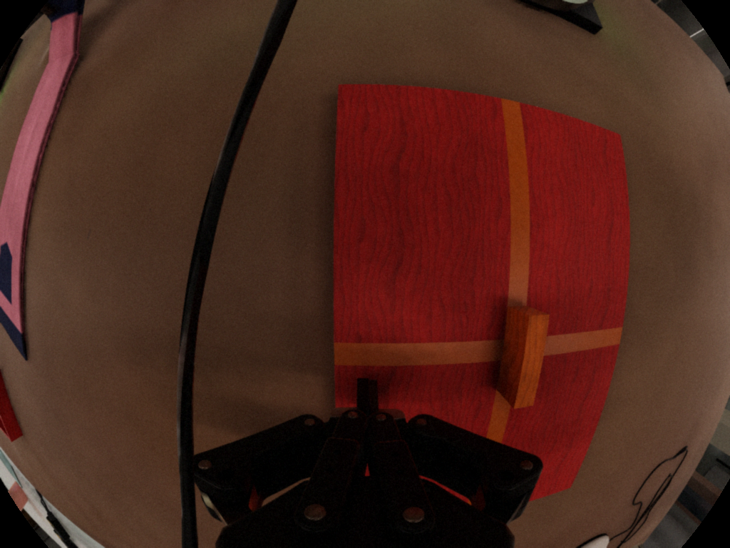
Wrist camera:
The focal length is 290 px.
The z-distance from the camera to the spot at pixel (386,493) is 7 centimeters.
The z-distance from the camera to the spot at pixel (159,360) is 18 centimeters.
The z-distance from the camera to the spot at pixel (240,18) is 16 centimeters.
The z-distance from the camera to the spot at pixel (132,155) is 17 centimeters.
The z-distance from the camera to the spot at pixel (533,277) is 16 centimeters.
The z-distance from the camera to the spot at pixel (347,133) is 15 centimeters.
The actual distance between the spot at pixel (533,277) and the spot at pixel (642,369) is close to 21 centimeters.
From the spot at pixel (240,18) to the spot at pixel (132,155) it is 15 centimeters.
